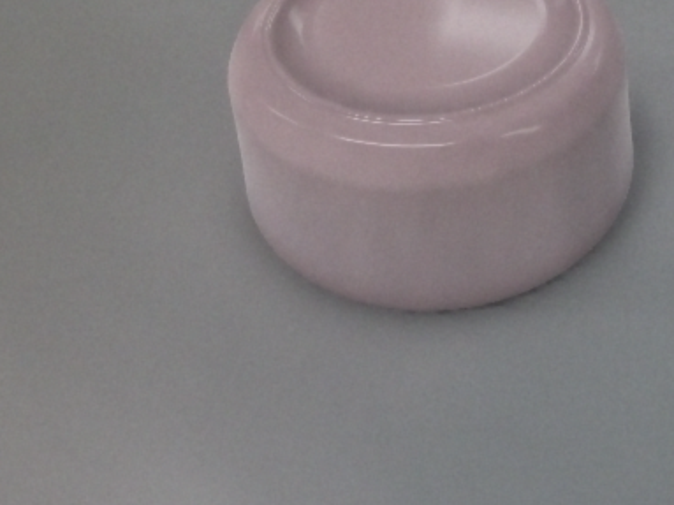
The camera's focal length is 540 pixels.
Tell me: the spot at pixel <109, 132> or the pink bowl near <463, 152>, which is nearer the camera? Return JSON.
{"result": "pink bowl near <463, 152>"}
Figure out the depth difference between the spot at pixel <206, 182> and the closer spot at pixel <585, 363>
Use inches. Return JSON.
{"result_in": 2.4}
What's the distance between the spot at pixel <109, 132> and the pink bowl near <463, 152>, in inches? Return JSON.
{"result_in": 5.4}
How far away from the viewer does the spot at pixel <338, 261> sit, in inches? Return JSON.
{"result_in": 5.3}
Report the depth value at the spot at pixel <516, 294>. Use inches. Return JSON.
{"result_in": 5.1}
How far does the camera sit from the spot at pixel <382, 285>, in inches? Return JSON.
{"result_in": 5.2}
